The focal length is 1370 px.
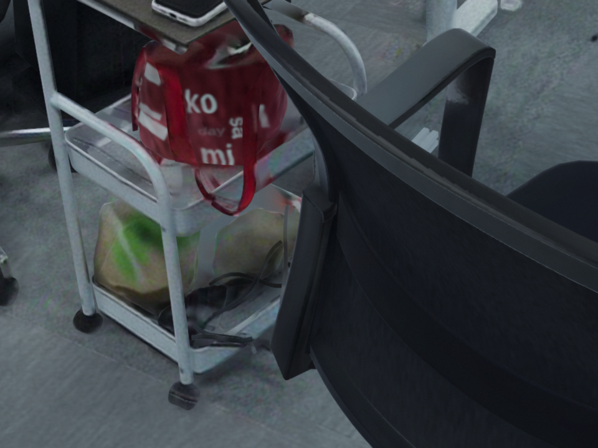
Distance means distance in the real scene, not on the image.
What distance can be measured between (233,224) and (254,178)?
31.1 centimetres

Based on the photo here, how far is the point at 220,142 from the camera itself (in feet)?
6.40

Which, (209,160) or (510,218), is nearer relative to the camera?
(510,218)

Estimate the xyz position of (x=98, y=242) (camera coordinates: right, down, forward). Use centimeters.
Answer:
(-31.4, 2.9, 214.8)

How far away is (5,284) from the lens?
2243 millimetres

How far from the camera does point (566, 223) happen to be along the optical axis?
154.4 cm

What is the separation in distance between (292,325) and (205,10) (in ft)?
1.37

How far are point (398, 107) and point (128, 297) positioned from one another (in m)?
0.81

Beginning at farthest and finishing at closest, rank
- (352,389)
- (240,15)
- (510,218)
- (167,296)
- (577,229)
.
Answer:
(167,296) → (577,229) → (352,389) → (240,15) → (510,218)

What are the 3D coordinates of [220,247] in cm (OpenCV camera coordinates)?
(-12.3, 3.7, 215.5)

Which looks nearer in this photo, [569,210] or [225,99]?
[569,210]

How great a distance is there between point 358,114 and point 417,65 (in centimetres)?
53.7

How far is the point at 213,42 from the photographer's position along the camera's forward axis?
190.0cm

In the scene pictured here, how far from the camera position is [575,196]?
5.165 ft

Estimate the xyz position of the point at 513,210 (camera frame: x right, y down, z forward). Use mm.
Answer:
(138, -9, 881)

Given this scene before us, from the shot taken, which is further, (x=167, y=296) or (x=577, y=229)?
(x=167, y=296)

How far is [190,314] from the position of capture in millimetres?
2072

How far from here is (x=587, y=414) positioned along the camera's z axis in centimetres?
111.9

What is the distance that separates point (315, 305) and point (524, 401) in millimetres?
319

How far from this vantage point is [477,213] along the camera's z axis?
918 millimetres

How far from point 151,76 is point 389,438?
0.76 m

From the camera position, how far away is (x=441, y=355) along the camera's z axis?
3.946ft

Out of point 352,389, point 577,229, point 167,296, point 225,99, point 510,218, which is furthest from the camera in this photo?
point 167,296
